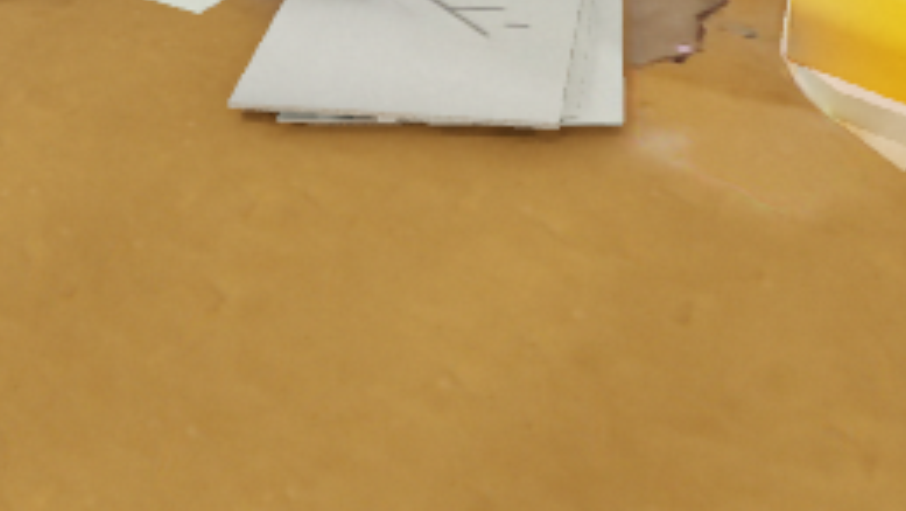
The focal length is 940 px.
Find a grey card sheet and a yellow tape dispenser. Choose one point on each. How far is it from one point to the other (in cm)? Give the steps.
Grey card sheet: at (522, 26), depth ~ 42.9 cm
Yellow tape dispenser: at (879, 40), depth ~ 33.6 cm
Gap across the image ~ 13.3 cm
Depth gap = 42.9 - 33.6 = 9.3 cm
Total distance = sqrt(gap across the image**2 + depth gap**2) = sqrt(13.3**2 + 9.3**2) = 16.2 cm
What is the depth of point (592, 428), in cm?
29.3
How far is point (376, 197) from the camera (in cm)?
38.5
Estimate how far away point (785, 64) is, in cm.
39.7
